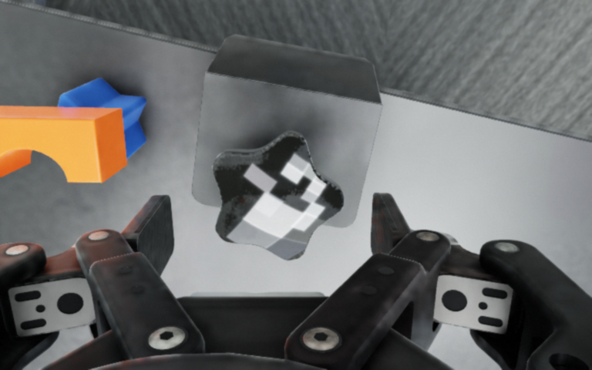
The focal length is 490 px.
Query: What is the projected distance from the fingertips to point (320, 166) along the approach direction, in inches? Use a full sentence.
Result: Ignoring sideways offset, point (320, 166) is ahead of the fingertips along the gripper's axis by 1.7 inches.
Query: hmm, point (311, 288)... left of my hand or right? Use a full sentence.
Result: Point (311, 288) is positioned to the gripper's right.
Query: What left-right and up-down translation of the end effector aligns it with point (320, 166), leaving depth alone, in inches? Use a full sentence.
Result: For the TCP to aim directly at point (320, 166), the required in-plane correction is 0.8 inches right and 0.2 inches up.
Query: Lateral shift needed to align the end effector with point (0, 159), in inches? Use a full sentence.
Result: For the fingers to line up with point (0, 159), the hand should shift 4.5 inches left.
Query: How far ahead along the tool axis is point (311, 288) from the TCP, in inches? Use a full sentence.
Result: Moving straight along its axis, the tool tip reaches the level of point (311, 288) after 3.9 inches.
Query: In the direction the gripper is pointing, how far off is point (0, 159), in inches? Use a full sentence.
Result: The gripper's remaining advance to be level with point (0, 159) is 1.1 inches.
